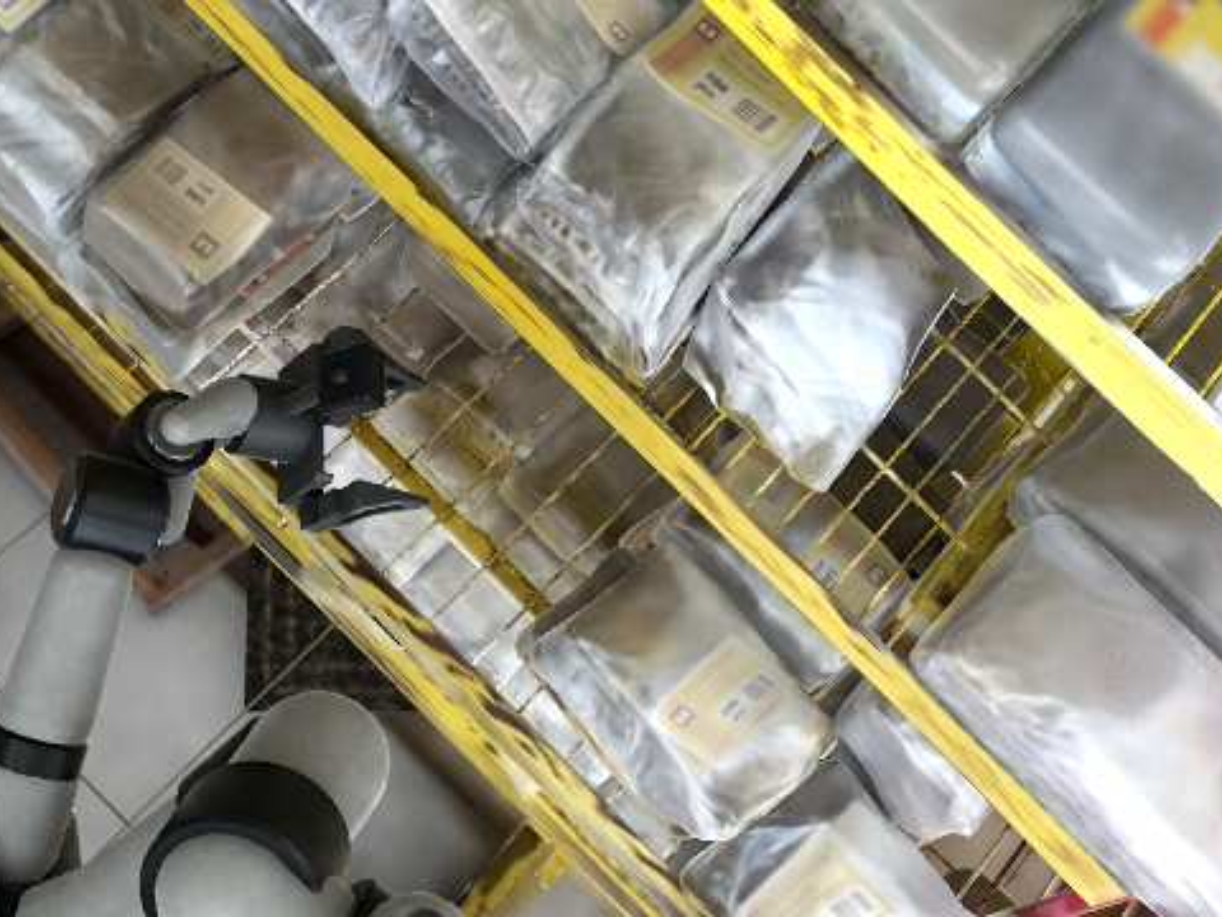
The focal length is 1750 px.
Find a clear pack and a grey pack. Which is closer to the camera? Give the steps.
Clear pack: pixel (675, 643), depth ≈ 123.7 cm
Grey pack: pixel (1136, 182), depth ≈ 88.3 cm
Comparison: 88.3 < 123.7
Answer: grey pack
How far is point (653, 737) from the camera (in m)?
1.216
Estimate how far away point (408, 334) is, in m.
1.471
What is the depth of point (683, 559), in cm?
126.2
